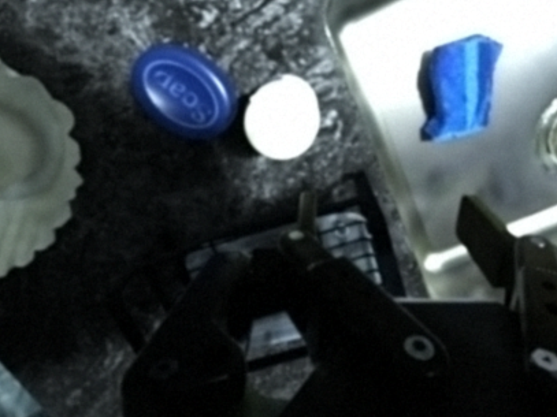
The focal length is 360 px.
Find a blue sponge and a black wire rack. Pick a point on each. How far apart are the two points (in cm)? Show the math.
Blue sponge: pixel (450, 79), depth ≈ 40.1 cm
Black wire rack: pixel (249, 239), depth ≈ 30.5 cm
Gap in the image plane ≈ 25.6 cm
Depth gap = 40.1 − 30.5 = 9.6 cm
Straight-line distance = √(gap in the image plane² + depth gap²) = √(25.6² + 9.6²) = 27.3 cm
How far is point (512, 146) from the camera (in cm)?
46.4
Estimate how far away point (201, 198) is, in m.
0.306
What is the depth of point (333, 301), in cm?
9.0
